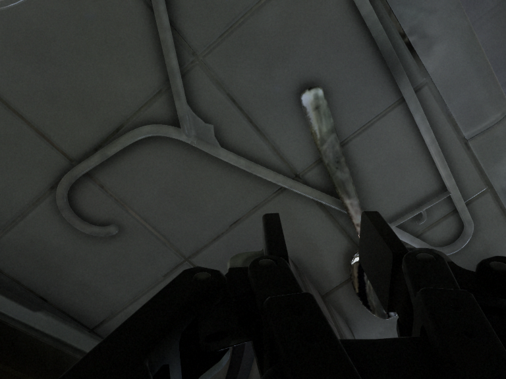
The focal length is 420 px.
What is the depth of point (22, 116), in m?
0.28
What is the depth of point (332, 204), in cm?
32.0
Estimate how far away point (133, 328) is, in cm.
9.4
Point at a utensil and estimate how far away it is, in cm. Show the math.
Pixel: (339, 170)
Edges: (324, 166), (345, 159)
Apparent size = √((345 - 324)² + (166 - 159)²) = 22 px
Actual size ≈ 1.6 cm
Distance from the camera = focal length × actual size / apparent size = 420 × 1.6 / 22 = 30.5 cm
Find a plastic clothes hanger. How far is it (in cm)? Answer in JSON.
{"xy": [192, 134], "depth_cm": 28.4}
